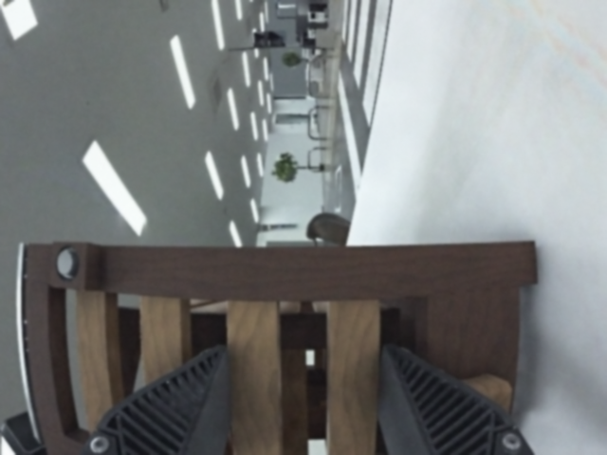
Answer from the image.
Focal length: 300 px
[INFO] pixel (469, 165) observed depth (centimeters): 14.4
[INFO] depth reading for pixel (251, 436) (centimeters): 8.0
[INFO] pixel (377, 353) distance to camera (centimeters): 8.6
